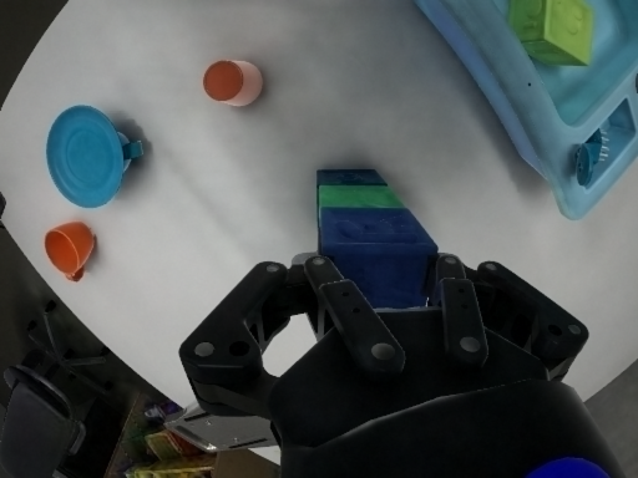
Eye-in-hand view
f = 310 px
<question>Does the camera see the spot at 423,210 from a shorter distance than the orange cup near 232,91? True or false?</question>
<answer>False.</answer>
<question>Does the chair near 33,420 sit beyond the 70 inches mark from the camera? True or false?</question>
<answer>False.</answer>
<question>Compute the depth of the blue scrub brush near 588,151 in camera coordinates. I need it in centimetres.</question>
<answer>14.7</answer>
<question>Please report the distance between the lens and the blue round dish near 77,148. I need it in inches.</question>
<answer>8.4</answer>
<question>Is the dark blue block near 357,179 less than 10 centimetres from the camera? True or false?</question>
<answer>False.</answer>
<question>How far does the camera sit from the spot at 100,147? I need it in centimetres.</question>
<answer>21.6</answer>
